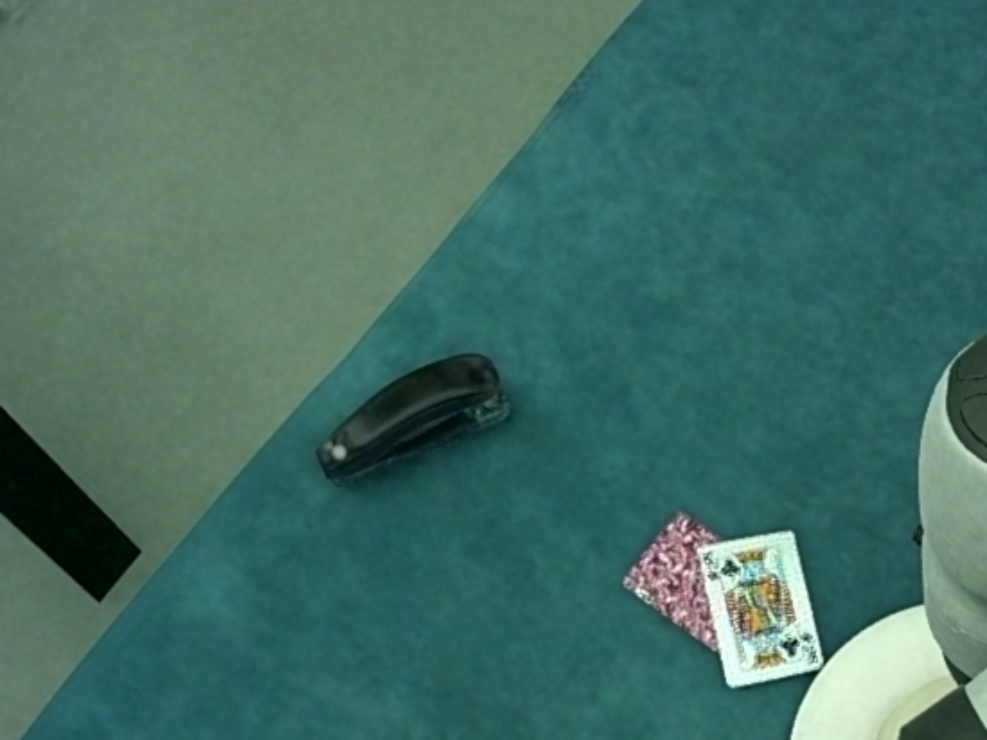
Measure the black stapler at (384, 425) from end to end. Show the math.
Physical size ≈ 11.4 cm
Edge pixels: (316, 454), (499, 378)
Size in pixels = sqrt((499 - 316)^2 + (454 - 378)^2) = 198 px
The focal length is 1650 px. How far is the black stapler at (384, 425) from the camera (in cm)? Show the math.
Distance from the camera = focal length * physical size / size in pixels = 1650 * 11.4 / 198 = 95.0 cm
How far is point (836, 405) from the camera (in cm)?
100.0
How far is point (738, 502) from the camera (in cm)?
97.5
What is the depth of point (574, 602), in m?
0.95
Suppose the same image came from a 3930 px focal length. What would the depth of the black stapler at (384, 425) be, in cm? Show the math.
Distance from the camera = focal length * physical size / size in pixels = 3930 * 11.4 / 198 = 226.3 cm
